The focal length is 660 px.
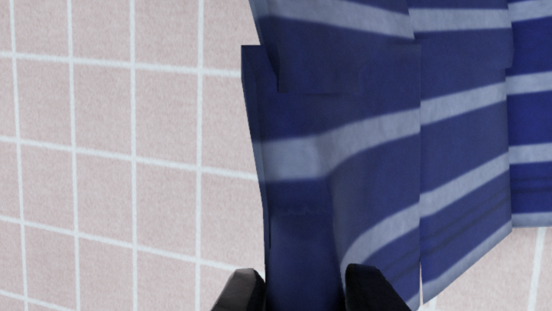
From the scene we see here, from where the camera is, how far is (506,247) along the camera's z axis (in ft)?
0.869

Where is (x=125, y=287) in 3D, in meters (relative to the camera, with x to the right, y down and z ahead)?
(-0.080, 0.070, 0.352)

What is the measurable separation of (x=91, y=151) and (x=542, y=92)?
0.221m

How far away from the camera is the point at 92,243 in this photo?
1.169 feet

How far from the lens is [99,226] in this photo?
352mm

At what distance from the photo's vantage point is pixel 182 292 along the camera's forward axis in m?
0.337

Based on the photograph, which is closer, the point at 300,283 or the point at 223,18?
the point at 300,283

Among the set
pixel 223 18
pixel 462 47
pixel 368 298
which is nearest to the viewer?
pixel 368 298

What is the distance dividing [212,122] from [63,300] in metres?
0.146

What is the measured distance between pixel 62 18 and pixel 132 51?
46mm

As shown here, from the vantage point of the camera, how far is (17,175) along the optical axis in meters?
0.371

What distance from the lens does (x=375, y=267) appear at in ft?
0.356

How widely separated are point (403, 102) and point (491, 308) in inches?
5.49

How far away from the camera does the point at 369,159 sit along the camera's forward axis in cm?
15.4

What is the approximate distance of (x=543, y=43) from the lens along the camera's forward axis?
237 mm

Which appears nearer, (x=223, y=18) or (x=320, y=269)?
(x=320, y=269)

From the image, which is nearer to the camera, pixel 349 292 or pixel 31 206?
pixel 349 292

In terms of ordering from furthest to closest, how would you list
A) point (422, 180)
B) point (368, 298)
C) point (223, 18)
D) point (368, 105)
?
point (223, 18) > point (422, 180) > point (368, 105) > point (368, 298)

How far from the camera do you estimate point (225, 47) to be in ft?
0.992

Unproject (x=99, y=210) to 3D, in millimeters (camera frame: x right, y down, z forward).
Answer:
(-93, 29, 350)

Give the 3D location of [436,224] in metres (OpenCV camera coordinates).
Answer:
(0.046, 0.020, 0.191)

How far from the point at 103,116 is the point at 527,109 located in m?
0.205
